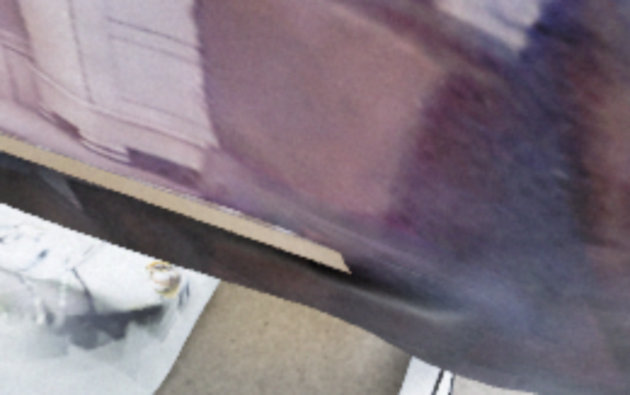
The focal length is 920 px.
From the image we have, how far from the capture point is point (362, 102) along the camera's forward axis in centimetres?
47.1

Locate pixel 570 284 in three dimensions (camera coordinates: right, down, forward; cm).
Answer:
(14.6, 5.0, 52.2)

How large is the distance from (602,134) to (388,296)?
0.776 feet

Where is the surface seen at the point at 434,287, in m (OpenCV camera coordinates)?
(0.075, 0.056, 0.573)

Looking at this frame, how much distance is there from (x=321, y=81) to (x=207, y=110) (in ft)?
0.303

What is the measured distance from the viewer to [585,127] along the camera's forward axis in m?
0.413

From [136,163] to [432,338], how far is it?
0.240 metres

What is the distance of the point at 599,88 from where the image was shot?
39.3 centimetres

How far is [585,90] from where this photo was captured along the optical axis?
0.397 meters

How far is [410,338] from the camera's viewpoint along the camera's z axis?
66.8cm

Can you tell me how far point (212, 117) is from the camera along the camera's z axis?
0.538m

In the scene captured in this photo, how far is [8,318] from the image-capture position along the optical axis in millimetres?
1308

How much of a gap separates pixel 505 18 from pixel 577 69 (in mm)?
37

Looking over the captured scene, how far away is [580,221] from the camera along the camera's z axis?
468 mm

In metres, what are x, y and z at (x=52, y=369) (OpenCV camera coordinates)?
(-0.387, 0.254, 1.344)

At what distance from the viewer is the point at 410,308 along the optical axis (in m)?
0.620
